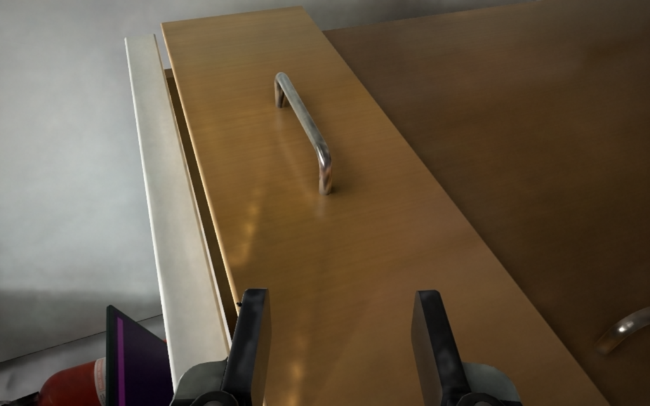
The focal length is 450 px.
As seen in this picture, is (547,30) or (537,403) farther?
(547,30)

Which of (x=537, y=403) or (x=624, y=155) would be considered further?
(x=624, y=155)

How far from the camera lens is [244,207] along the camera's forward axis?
28.1cm

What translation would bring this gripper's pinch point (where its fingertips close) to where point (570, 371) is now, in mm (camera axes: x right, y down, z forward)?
(112, 47, 70)

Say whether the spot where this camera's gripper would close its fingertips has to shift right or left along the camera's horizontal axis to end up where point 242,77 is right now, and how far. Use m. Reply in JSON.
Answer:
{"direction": "left", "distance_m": 0.075}

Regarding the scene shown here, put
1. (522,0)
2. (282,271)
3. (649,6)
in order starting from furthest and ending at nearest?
(522,0) → (649,6) → (282,271)

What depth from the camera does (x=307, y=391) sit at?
0.205m

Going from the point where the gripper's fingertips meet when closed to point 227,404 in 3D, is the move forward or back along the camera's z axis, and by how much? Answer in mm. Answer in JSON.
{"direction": "back", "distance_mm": 45}

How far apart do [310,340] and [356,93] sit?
0.221 m

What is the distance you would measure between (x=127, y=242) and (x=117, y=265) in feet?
0.193

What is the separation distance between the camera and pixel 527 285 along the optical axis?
0.288 m

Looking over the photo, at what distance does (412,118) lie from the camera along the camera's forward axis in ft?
1.336

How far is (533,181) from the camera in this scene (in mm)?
355

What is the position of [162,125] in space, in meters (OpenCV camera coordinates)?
(-0.128, -0.061, 0.357)

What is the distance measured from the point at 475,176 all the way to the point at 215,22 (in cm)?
29.5

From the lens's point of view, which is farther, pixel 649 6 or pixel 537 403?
pixel 649 6

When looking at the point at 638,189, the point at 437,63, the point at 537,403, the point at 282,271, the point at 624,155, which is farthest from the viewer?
the point at 437,63

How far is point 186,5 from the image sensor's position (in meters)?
0.517

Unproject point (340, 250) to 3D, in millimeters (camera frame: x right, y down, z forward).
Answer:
(9, 27, 261)

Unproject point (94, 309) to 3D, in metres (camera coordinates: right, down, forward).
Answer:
(-0.416, 0.192, 0.819)

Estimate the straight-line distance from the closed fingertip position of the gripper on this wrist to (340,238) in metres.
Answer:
0.122

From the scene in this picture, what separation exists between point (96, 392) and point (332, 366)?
26.73 inches

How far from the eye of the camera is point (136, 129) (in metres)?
0.601

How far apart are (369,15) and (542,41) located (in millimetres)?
219

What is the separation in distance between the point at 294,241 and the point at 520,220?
0.561ft

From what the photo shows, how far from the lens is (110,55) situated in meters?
0.525

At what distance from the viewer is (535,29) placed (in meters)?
0.540
